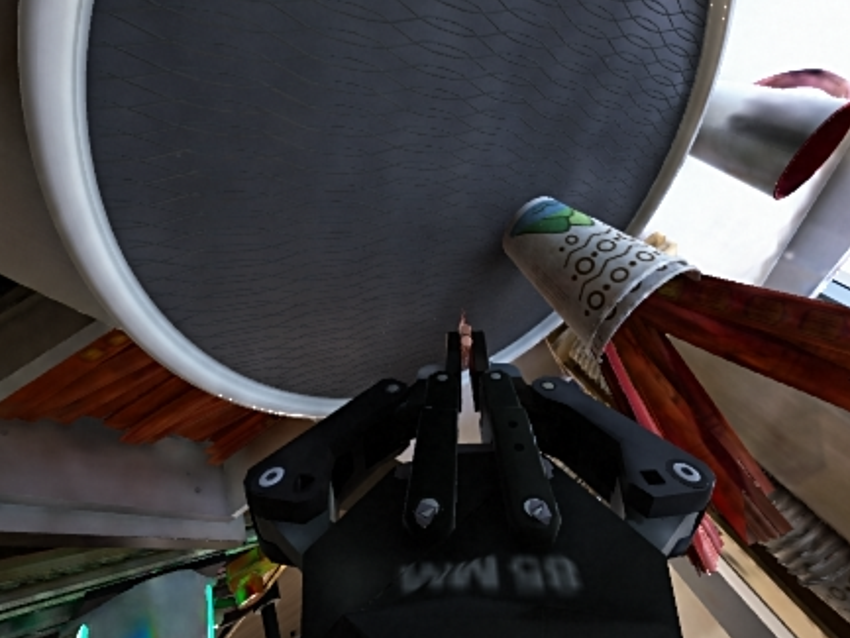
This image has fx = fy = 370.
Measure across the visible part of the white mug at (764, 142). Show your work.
Actual size ~ 12.4 cm
Endpoints: (744, 184), (801, 69)
Size in pixels = sqrt((801 - 744)**2 + (184 - 69)**2) = 128 px
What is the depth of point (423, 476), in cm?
9.5
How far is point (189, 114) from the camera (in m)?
0.151
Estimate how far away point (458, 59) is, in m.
0.196
